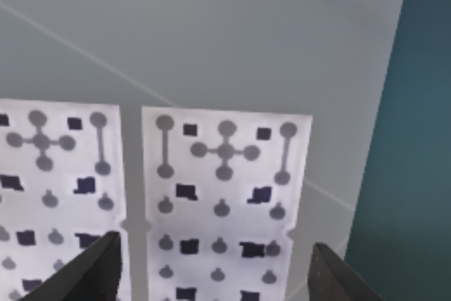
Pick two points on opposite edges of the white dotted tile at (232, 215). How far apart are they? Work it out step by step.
True size ≈ 4.4 cm
Endpoints: (145, 211), (295, 219)
Size in pixels = √((295 − 145)² + (219 − 211)²) = 150 px
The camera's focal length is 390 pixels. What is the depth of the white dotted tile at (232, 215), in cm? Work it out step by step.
Depth = focal length × true size / size in pixels = 390 × 4.4 / 150 = 11.4 cm
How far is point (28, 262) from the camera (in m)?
0.123
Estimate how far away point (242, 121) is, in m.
0.101
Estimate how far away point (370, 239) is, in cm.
12.1
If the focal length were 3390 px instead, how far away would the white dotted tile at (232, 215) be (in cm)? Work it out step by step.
Depth = focal length × true size / size in pixels = 3390 × 4.4 / 150 = 99.4 cm
